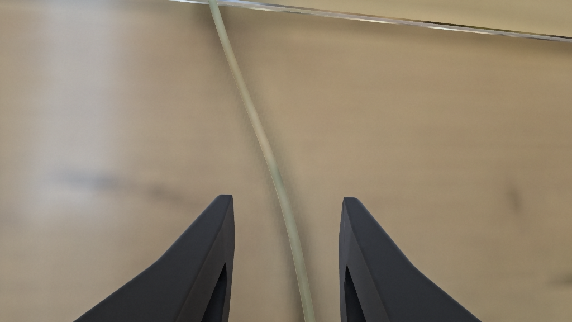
aim check on the spot at (313, 317), tolerance 40 mm
True or false?

False

Does the spot at (246, 93) appear on the right-hand side relative to the gripper? True or false?

False

What's the camera's distance to the spot at (308, 308)?

Roughly 173 mm

How far away from the viewer does the spot at (313, 317) sit?

Roughly 174 mm

Camera-to-spot at (246, 93) range?

Roughly 163 mm

